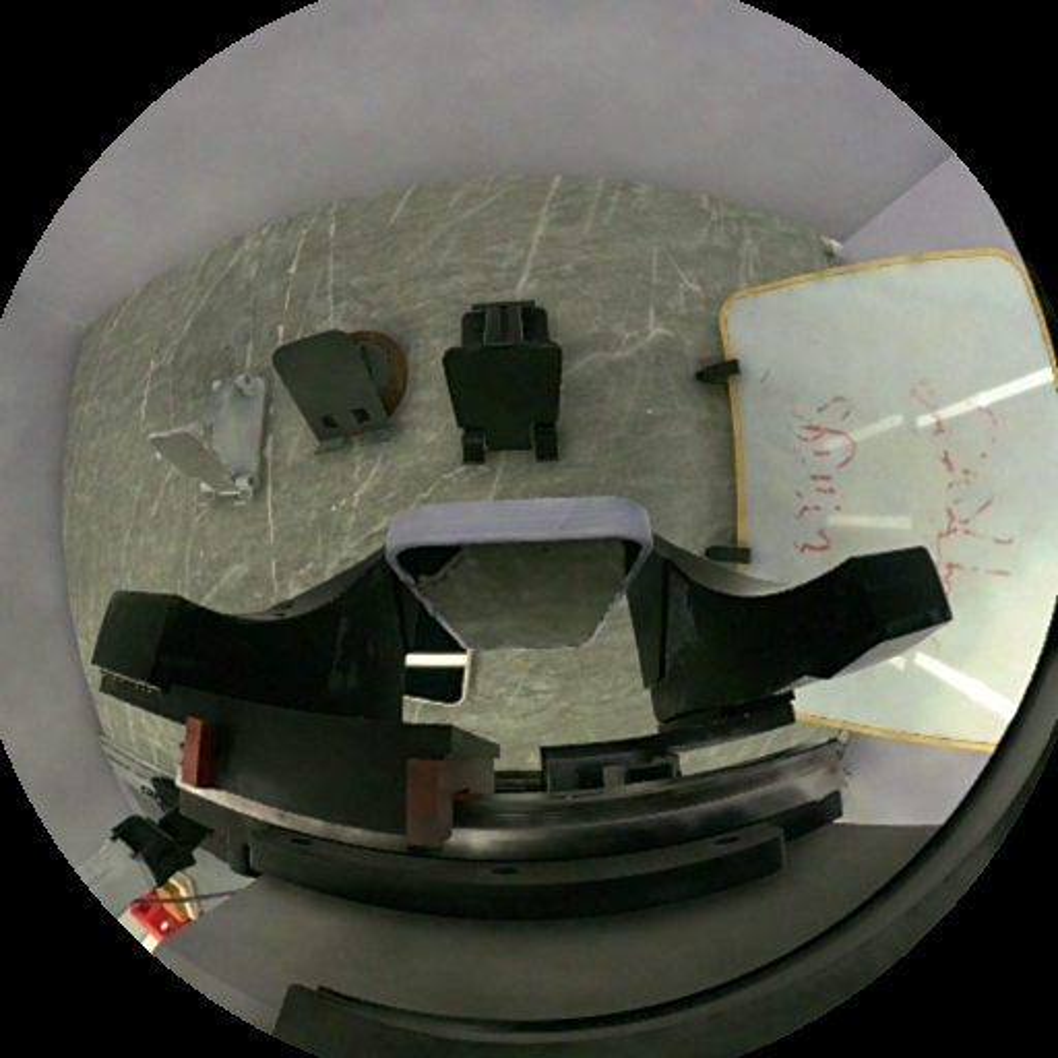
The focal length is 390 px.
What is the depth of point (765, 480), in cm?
26.2
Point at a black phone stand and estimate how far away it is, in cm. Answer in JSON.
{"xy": [494, 395], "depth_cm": 23.5}
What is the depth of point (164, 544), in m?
0.300
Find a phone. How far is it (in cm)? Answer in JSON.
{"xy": [470, 548], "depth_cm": 10.2}
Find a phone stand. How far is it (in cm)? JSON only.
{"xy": [321, 366], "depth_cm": 23.0}
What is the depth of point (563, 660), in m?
0.310
